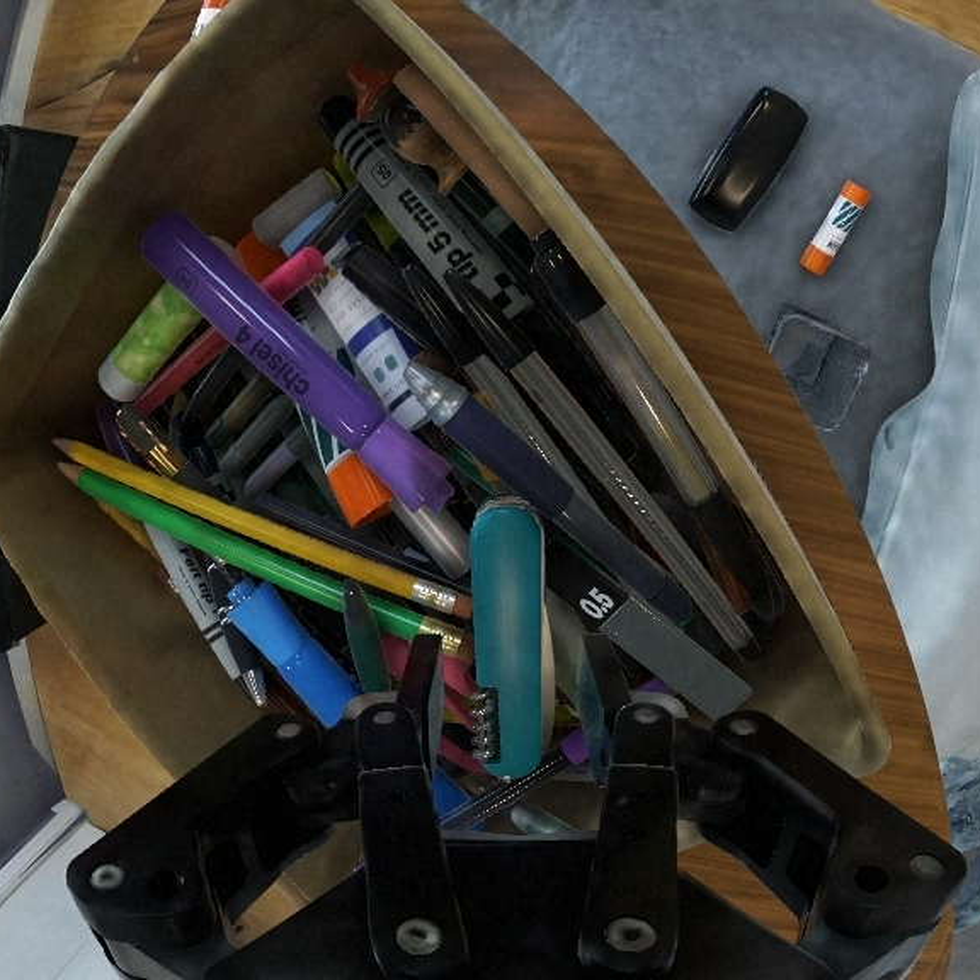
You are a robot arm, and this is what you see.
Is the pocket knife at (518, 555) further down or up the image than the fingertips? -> up
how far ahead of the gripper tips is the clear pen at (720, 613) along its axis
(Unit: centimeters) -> approx. 1.2 cm
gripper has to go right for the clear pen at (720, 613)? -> yes
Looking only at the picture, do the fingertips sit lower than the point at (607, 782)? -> no
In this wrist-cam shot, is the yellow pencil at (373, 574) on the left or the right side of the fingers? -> left
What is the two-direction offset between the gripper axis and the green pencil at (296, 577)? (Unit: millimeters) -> left: 65 mm; up: 12 mm
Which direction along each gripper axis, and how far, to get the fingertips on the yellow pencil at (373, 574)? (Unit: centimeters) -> left: 4.1 cm; up: 1.2 cm; forward: 3.3 cm
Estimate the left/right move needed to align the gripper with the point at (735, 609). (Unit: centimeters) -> right: 6.6 cm
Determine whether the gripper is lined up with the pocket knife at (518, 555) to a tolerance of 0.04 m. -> yes
